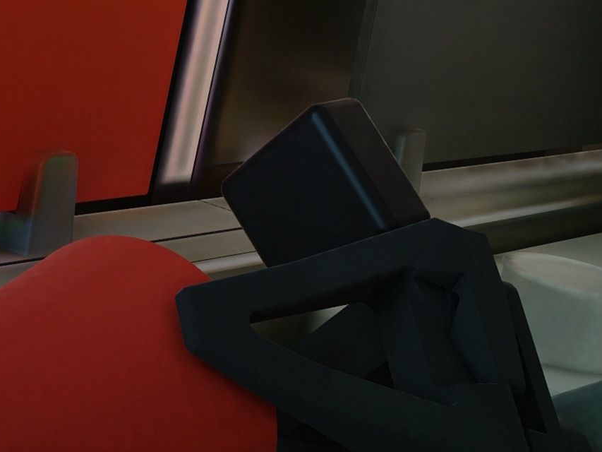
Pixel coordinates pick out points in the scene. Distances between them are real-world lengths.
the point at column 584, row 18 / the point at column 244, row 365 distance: 71.4 inches
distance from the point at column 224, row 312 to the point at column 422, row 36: 58.3 inches
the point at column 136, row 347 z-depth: 17.5 inches
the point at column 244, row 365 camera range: 17.7 inches
